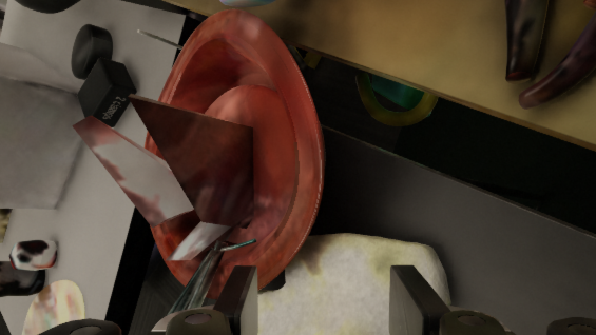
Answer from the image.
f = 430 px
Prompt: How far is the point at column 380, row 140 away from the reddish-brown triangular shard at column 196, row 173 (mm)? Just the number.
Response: 904

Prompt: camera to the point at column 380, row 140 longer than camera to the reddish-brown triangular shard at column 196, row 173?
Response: Yes

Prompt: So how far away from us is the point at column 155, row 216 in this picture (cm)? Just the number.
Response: 27.8

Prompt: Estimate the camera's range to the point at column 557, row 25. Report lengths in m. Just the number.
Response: 0.168

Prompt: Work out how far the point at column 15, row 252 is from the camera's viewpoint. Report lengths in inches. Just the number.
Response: 28.1

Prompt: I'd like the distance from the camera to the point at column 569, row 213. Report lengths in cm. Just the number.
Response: 80.0

